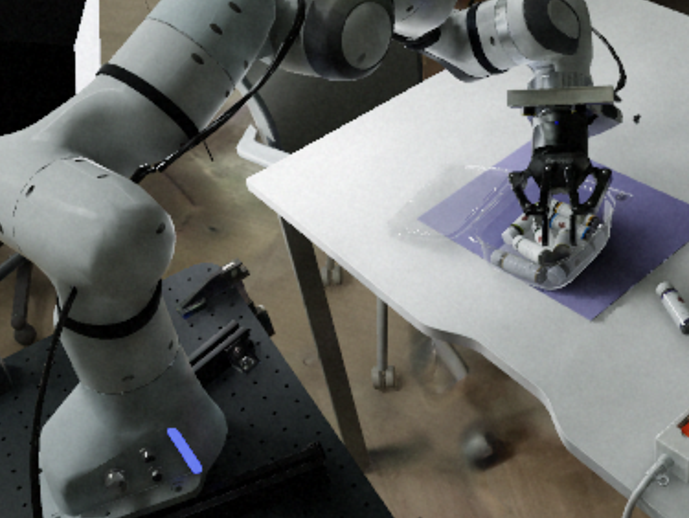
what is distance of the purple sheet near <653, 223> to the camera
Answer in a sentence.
The estimated depth of the purple sheet near <653, 223> from the camera is 4.7 ft.
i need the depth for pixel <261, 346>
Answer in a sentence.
Pixel <261, 346> is at a depth of 4.4 ft.
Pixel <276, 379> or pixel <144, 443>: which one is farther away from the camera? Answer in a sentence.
Seen from the camera, of pixel <276, 379> and pixel <144, 443> the further one is pixel <276, 379>.
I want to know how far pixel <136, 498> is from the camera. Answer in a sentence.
The depth of pixel <136, 498> is 3.8 ft.
